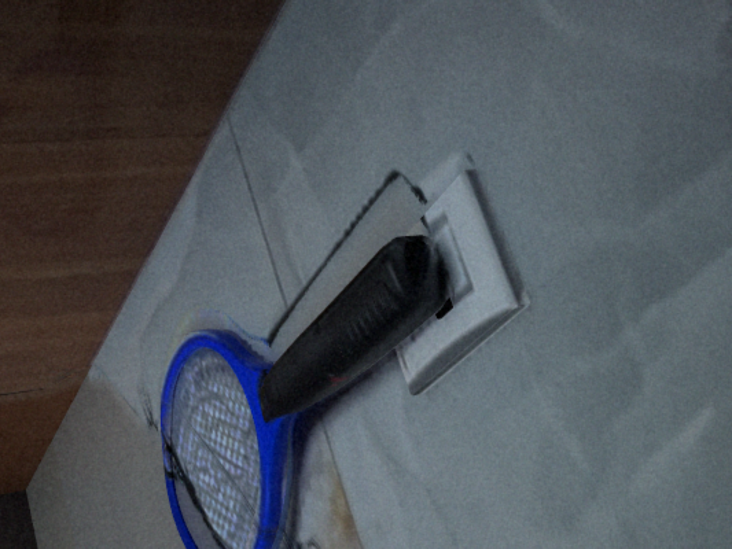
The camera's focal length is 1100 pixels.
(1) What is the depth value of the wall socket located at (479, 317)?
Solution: roughly 0.548 m
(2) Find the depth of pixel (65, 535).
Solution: roughly 1.378 m
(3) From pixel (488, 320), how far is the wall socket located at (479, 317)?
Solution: roughly 0.007 m
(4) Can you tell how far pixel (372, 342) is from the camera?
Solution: roughly 0.592 m
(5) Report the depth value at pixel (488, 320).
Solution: roughly 0.542 m
